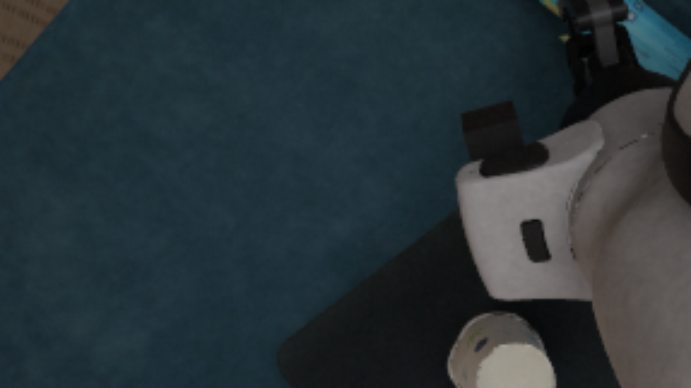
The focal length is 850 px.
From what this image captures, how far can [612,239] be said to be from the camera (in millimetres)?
288

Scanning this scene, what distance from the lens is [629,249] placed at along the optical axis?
0.899ft

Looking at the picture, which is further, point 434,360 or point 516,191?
point 434,360

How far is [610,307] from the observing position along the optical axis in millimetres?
275

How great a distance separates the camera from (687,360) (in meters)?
0.227

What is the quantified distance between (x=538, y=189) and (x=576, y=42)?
5.36 inches

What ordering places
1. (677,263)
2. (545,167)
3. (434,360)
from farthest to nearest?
(434,360) > (545,167) > (677,263)

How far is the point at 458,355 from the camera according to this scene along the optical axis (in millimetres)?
621

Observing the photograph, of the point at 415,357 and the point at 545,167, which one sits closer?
the point at 545,167

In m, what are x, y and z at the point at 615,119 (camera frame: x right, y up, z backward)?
(0.113, 0.031, -0.346)

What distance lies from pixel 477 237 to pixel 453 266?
272 mm

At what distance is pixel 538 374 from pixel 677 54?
0.821 feet

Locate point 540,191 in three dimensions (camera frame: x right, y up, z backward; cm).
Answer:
(8.2, 0.1, -35.0)

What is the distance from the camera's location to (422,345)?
0.640 m

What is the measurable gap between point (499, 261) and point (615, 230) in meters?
0.090

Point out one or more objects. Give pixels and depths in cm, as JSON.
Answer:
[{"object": "white paper cup", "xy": [504, 357], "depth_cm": 56.0}]

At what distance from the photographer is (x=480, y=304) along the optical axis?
0.639m

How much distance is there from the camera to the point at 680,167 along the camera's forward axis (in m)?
0.260
